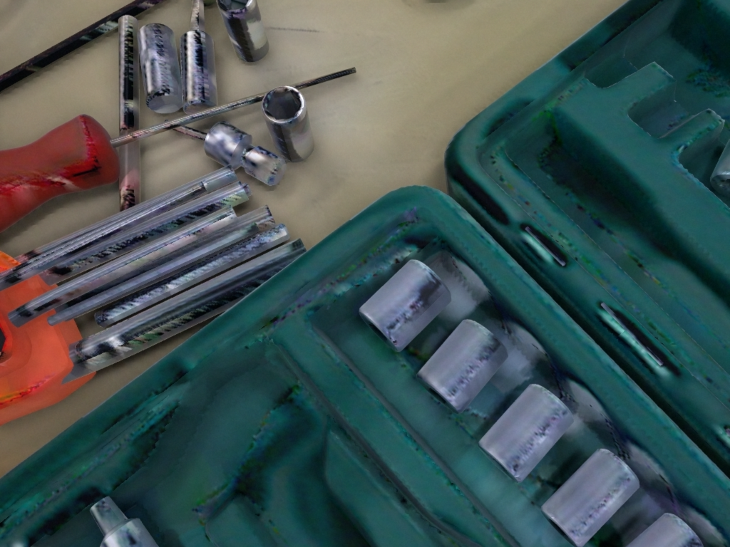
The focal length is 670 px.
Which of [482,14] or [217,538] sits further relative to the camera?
[482,14]

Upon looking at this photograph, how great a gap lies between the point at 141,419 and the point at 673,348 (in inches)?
5.04

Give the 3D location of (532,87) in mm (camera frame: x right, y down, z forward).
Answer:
(45, -49, 177)

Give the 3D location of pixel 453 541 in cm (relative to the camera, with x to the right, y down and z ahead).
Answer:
(2.2, 6.5, 16.2)

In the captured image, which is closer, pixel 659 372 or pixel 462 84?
pixel 659 372

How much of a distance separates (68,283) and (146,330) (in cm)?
2.3

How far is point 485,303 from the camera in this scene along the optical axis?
0.576ft

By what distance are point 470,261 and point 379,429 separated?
4.7 centimetres

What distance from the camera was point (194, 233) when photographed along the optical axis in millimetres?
175

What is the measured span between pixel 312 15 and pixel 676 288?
139mm

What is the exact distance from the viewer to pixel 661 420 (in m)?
0.152

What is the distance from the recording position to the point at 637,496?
0.163 m

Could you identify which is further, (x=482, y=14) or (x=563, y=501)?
(x=482, y=14)

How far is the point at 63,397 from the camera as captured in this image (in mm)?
183

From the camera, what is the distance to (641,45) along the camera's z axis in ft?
0.648

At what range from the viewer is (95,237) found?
0.577ft

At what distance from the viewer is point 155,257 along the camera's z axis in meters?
0.175

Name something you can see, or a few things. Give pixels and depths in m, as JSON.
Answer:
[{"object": "red handled screwdriver", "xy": [45, 174], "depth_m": 0.185}, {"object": "standing socket", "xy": [233, 12], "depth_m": 0.190}, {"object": "small metal connector", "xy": [261, 164], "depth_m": 0.193}, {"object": "long dark hex key", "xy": [35, 63], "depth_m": 0.211}]
